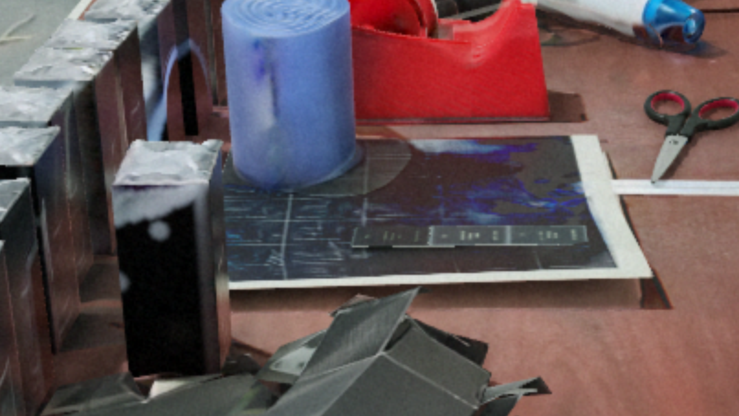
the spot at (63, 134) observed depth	73.3 cm.
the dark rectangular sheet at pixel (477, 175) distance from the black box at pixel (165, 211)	28.9 cm.
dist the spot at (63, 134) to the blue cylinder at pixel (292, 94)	16.1 cm.
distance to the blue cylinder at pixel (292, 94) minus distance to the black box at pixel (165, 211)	20.8 cm.
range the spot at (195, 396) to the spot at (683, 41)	56.3 cm.
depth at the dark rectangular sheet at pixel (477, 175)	88.3 cm.
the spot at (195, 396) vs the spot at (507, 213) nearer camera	The spot at (195, 396).
